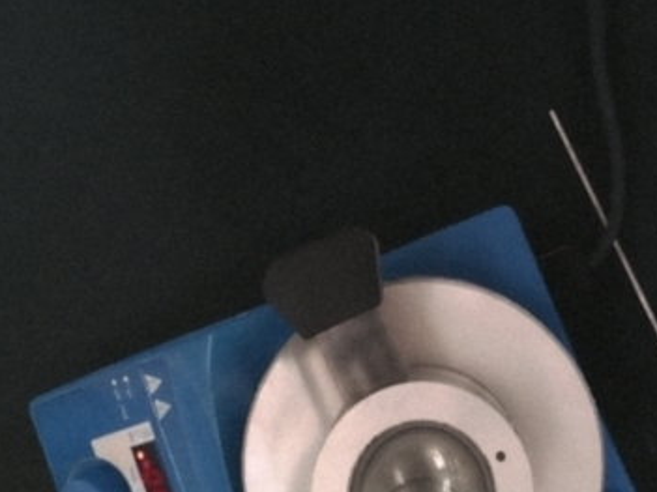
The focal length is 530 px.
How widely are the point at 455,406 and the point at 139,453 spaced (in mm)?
170

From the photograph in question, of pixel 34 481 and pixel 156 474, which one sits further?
pixel 34 481

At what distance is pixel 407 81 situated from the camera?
30.5 cm

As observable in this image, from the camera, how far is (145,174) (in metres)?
0.337

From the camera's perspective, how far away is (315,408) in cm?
22.4

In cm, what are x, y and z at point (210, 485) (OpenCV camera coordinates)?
(-4.8, 10.6, 27.1)

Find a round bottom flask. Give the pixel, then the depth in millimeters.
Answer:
[448,487], 165 millimeters

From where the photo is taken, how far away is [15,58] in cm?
35.0

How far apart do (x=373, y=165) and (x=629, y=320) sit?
6.82 inches

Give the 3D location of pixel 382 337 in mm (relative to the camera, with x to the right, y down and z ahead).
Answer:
(22, 32, 195)

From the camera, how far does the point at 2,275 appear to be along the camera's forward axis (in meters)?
0.355

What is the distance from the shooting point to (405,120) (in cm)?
30.5

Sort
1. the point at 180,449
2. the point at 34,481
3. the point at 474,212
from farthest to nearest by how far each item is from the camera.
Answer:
the point at 34,481
the point at 474,212
the point at 180,449

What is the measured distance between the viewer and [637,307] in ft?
0.927

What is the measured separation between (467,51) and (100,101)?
22.0cm

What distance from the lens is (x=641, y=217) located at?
280 mm

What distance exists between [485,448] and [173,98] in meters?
0.260

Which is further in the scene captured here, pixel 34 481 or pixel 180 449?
pixel 34 481
